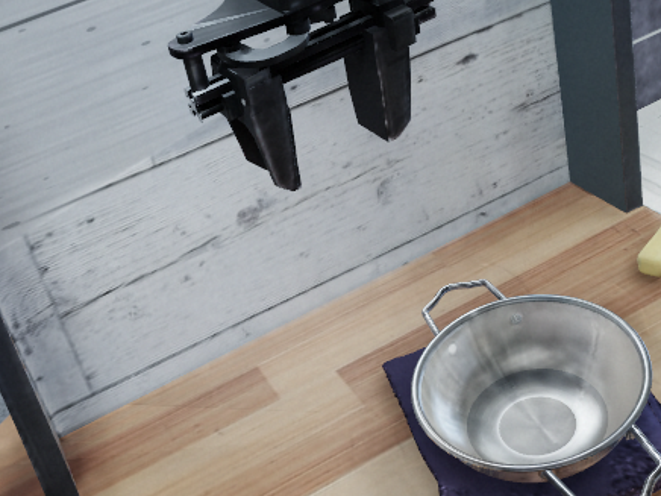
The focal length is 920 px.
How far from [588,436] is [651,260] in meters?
0.119

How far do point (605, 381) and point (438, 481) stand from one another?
0.275 ft

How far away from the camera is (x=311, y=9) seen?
0.298 metres

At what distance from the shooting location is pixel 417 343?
0.477 meters

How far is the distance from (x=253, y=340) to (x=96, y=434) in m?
0.094

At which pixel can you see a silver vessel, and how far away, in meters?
(507, 378), 0.429 meters

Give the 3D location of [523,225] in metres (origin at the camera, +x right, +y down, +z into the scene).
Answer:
(0.111, -0.014, 0.539)

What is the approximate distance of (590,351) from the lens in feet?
1.371

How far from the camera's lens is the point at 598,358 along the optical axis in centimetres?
41.5

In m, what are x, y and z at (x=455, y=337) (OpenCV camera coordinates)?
(0.056, 0.039, 0.425)

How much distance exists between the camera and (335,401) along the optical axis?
0.456 m

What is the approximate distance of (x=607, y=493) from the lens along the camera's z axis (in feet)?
1.228

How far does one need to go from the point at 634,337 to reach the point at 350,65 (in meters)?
0.165

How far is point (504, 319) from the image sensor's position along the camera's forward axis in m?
0.431

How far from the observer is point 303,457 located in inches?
17.01
